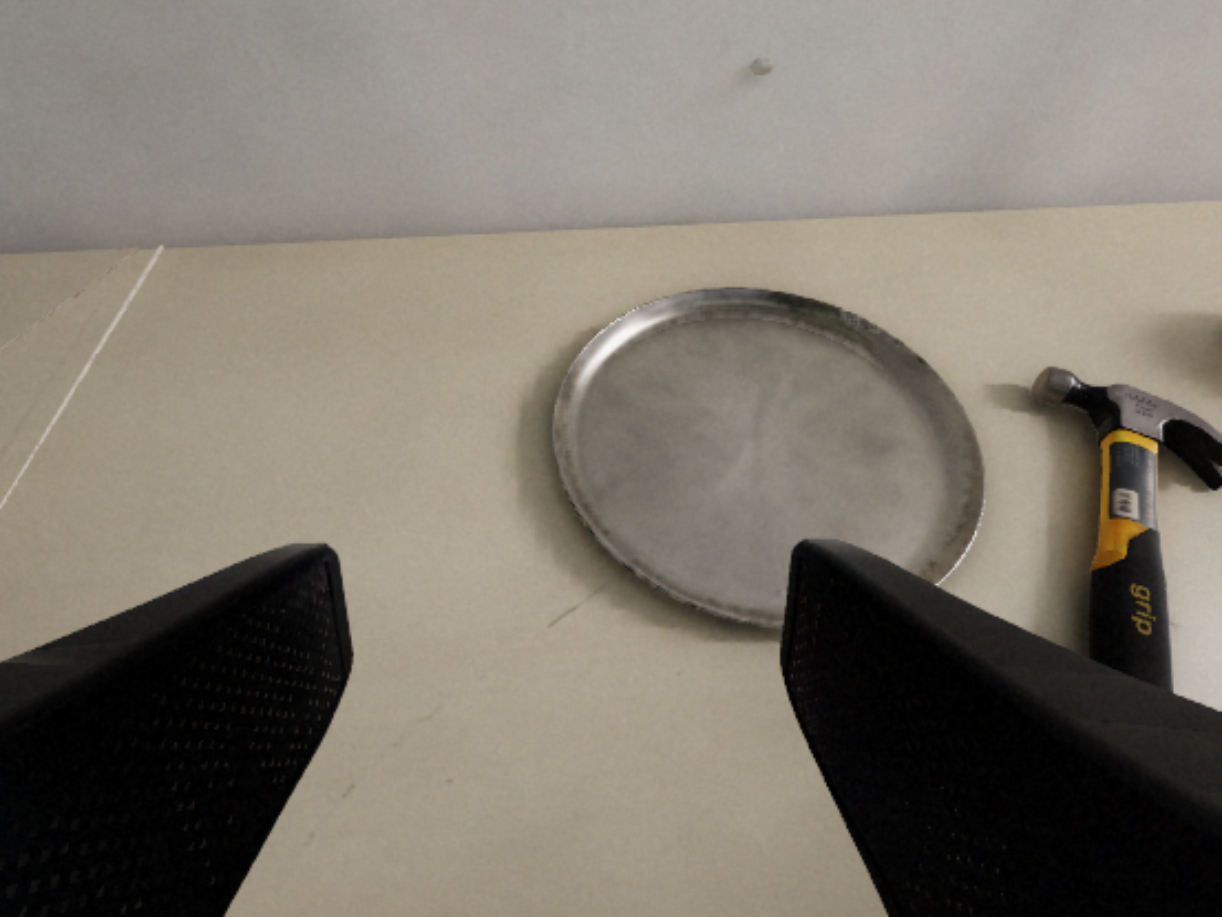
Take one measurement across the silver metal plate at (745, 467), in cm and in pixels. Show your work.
Actual size ≈ 25.9 cm
Opposite edges: (572, 505), (956, 397)
Size in the image = sqrt((956 - 572)^2 + (505 - 397)^2) = 399 px
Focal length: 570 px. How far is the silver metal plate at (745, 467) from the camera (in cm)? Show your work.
Depth = focal length * actual size / size in the image = 570 * 25.9 / 399 = 37.0 cm
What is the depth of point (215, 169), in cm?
44.8
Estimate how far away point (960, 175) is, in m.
0.490
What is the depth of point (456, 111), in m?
0.425
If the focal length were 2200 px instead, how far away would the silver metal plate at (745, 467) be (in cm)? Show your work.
Depth = focal length * actual size / size in the image = 2200 * 25.9 / 399 = 142.8 cm
